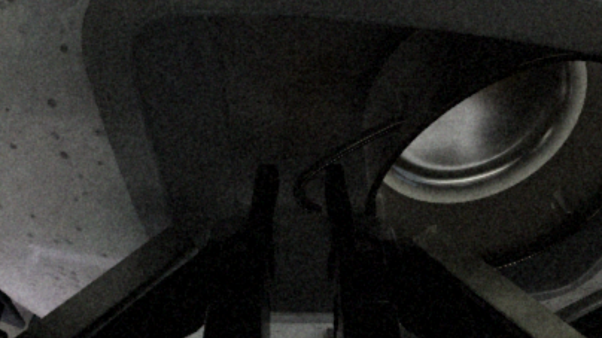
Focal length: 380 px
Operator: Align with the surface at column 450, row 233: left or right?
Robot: right
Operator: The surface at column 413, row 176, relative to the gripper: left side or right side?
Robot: right
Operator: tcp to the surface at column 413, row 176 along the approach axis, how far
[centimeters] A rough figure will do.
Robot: 6
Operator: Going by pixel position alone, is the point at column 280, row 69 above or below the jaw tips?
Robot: above
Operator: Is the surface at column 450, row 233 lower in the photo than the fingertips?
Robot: yes
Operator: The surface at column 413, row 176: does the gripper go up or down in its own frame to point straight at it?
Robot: down
